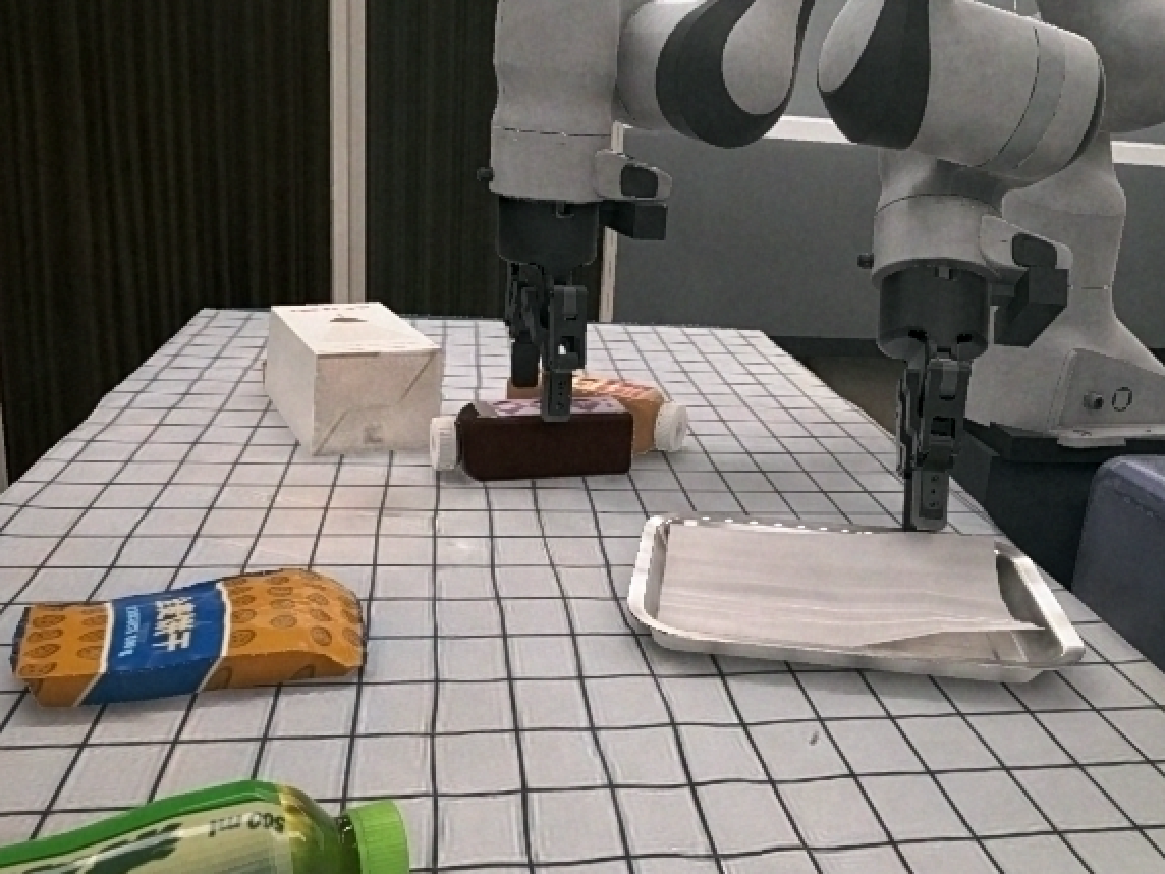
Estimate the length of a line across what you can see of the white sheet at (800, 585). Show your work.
Real size ≈ 21.3 cm
Edge pixels: (664, 581), (999, 592)
Apparent size = sqrt((999 - 664)^2 + (592 - 581)^2) = 335 px
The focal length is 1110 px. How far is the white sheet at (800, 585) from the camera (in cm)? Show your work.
Distance from the camera = focal length * real size / apparent size = 1110 * 21.3 / 335 = 70.6 cm
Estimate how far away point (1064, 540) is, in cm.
106.8
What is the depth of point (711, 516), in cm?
76.1
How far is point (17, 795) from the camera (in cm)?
45.3
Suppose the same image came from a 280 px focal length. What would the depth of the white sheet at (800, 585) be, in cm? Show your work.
Distance from the camera = focal length * real size / apparent size = 280 * 21.3 / 335 = 17.8 cm
